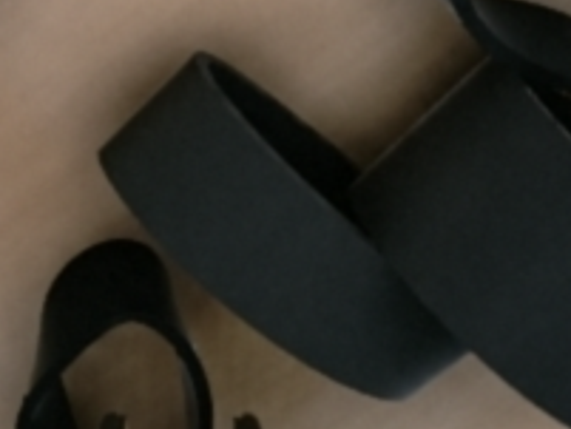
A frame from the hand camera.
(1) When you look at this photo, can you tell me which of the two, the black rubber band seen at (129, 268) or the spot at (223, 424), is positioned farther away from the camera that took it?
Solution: the spot at (223, 424)
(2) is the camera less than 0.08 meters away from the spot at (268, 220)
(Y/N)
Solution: N
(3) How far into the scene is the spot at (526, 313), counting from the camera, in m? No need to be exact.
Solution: 0.11 meters
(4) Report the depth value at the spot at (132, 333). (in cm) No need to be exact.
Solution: 15 centimeters
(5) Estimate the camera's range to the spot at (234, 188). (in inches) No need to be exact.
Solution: 5 inches
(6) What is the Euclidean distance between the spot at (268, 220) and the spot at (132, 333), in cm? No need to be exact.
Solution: 4 centimeters
